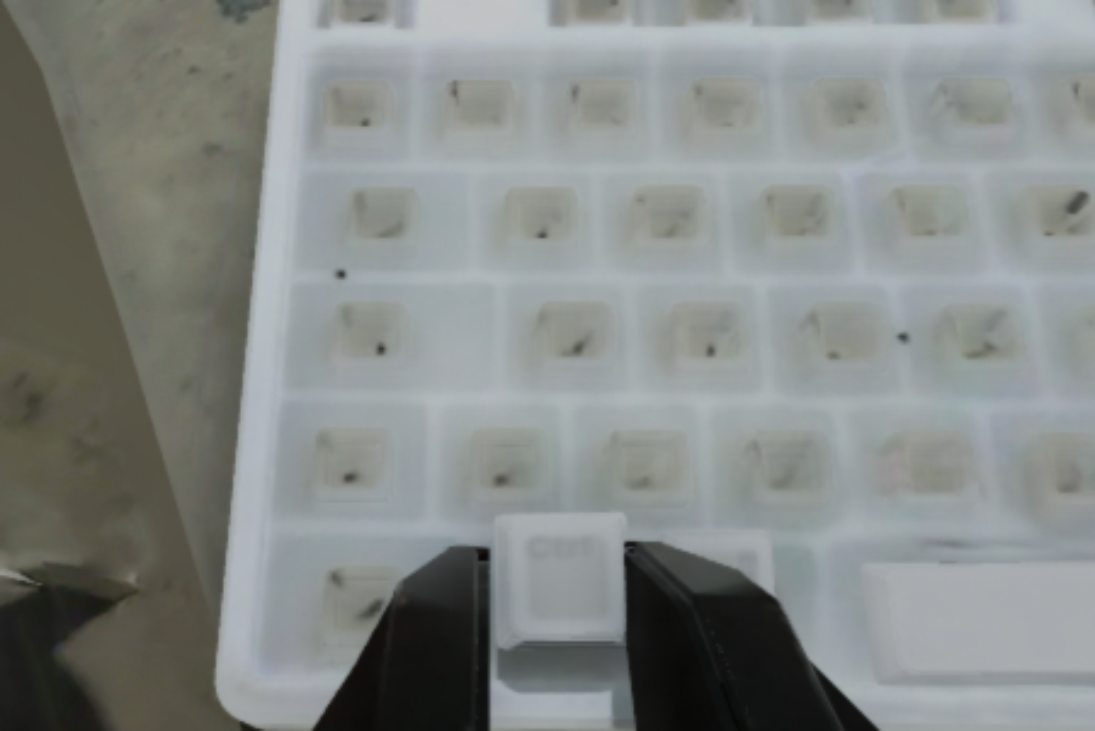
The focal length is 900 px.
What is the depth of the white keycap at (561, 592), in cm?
10.0
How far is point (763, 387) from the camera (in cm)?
13.1
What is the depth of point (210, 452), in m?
0.141
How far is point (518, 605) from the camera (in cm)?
10.2
